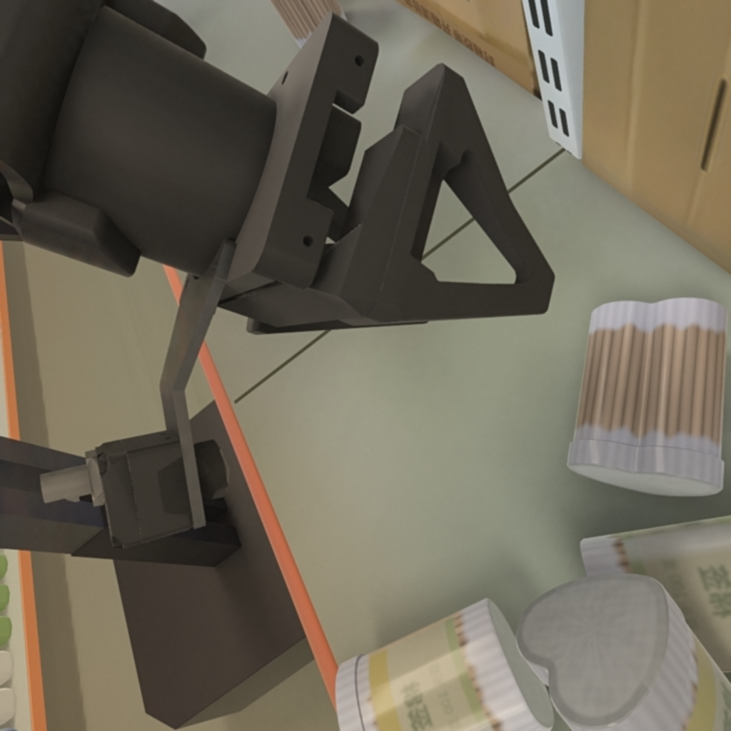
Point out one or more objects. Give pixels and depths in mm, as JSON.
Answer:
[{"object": "swab tub", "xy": [642, 369], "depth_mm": 217}]

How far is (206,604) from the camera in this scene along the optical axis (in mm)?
1116

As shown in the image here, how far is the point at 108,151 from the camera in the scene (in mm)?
121

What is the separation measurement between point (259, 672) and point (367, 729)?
96.8 centimetres

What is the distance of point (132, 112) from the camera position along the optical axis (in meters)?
0.12

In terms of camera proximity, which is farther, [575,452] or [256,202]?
[575,452]

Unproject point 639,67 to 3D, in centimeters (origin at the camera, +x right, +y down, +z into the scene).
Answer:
(11.7, -12.8, 22.5)

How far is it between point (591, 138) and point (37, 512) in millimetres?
831

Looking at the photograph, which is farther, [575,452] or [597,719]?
[575,452]

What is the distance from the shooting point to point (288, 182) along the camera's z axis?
0.376 feet

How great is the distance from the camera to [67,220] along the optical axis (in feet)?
0.41

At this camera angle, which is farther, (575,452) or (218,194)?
(575,452)

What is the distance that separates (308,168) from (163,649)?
126.7 cm

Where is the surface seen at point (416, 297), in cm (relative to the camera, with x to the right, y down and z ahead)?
(1.2, -1.7, 12.8)

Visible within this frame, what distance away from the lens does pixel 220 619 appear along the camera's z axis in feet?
3.57

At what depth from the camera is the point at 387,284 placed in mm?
121

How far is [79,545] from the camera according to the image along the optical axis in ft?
2.78

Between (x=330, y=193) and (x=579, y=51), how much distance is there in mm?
153
